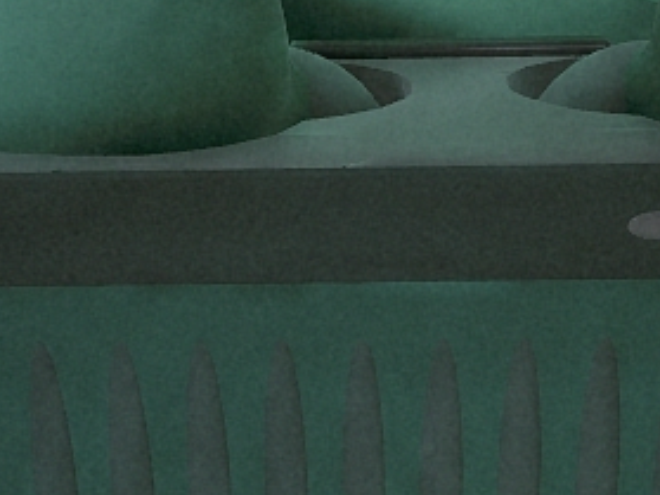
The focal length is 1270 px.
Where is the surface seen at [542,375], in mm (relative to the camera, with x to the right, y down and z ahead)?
(8, 5, 47)

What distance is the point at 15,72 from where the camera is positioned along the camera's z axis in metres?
0.047

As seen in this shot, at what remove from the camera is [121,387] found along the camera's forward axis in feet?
0.156

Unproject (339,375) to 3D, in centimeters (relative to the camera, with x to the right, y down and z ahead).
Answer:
(0.0, 0.5, 4.7)

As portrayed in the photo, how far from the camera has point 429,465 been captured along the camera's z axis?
48 mm

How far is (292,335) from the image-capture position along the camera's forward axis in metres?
0.047

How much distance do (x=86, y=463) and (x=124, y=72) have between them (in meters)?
0.015

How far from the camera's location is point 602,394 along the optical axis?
1.86 inches

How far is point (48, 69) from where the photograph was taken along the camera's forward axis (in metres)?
0.046

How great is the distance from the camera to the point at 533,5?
0.064 m

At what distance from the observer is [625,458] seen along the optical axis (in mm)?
48

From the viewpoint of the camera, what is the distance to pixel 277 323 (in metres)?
0.047

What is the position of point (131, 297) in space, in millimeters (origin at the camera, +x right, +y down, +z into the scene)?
(-7, 2, 47)

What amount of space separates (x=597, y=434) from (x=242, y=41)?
2.0 cm

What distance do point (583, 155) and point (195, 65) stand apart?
0.047 feet
